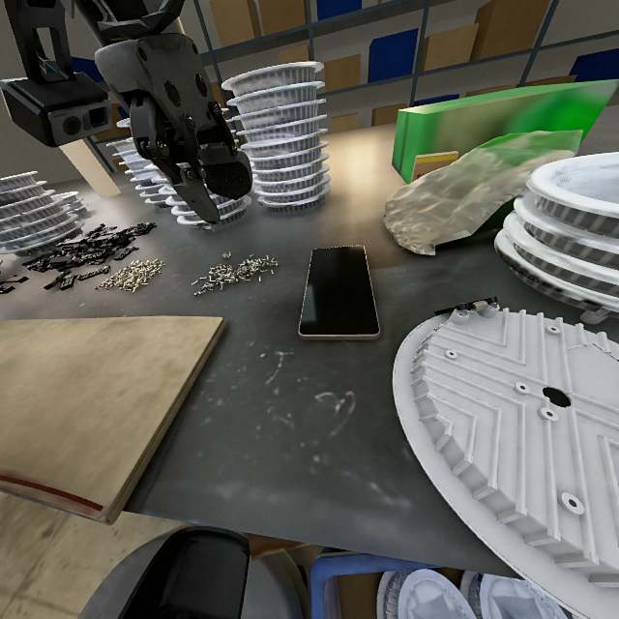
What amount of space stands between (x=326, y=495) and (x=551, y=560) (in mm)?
105

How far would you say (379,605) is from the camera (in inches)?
17.54

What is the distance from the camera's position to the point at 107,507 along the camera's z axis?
0.12 metres

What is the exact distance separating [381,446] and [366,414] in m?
0.02

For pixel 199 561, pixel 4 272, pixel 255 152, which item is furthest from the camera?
pixel 199 561

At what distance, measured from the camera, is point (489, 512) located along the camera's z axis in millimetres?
104

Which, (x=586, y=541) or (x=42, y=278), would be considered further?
(x=42, y=278)

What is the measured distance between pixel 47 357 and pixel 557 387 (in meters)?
0.45

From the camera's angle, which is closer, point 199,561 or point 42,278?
point 42,278

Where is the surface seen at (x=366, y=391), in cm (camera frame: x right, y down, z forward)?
(4.5, 6.6, 15.8)

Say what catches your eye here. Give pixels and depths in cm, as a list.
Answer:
- black phone (335, 301): 22.2 cm
- beige rectangular slab (70, 431): 15.5 cm

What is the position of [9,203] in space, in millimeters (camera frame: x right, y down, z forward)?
(-647, -228, 425)

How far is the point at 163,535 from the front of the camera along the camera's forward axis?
1.934 feet

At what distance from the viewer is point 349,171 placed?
0.65 metres

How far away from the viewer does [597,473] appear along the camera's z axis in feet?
0.31

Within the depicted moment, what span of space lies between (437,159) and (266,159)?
32.2 cm

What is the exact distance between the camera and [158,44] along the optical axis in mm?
130

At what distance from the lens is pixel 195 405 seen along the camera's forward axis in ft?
0.56
